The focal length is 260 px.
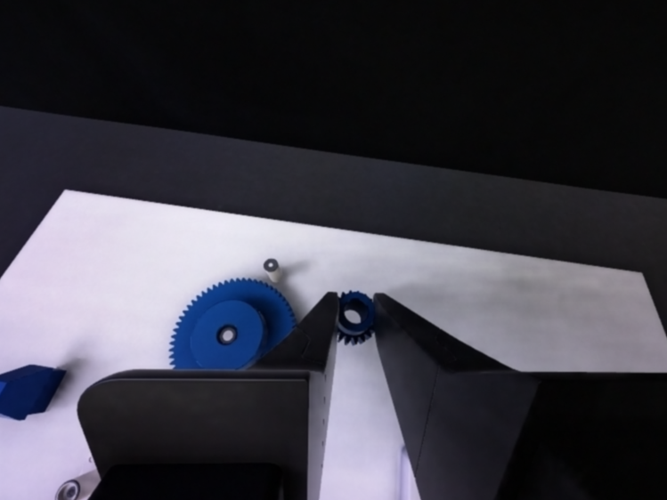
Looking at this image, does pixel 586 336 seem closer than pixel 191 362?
No

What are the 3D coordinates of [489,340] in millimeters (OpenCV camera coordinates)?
(87, 50, 145)

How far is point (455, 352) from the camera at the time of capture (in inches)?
2.43

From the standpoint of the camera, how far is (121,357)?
13.6cm

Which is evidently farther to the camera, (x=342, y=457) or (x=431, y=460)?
(x=342, y=457)

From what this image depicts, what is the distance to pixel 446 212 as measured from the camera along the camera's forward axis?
0.189m

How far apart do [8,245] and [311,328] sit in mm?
222

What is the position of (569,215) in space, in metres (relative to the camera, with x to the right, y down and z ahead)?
(0.174, -0.026, 0.191)

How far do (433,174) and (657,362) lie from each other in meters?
0.169

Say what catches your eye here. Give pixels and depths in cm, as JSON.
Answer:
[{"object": "blue gear", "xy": [352, 334], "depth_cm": 10.8}, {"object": "blue small angular block", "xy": [32, 389], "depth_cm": 11.7}]

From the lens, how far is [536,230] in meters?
0.184

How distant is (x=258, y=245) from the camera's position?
0.165 m

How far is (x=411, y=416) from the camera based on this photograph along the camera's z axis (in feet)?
0.230

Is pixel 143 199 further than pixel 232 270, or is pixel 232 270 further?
pixel 143 199

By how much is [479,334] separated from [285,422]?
0.145 metres

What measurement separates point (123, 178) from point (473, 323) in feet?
0.836

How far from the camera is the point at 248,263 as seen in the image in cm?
16.0

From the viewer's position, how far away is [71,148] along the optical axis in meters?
0.201
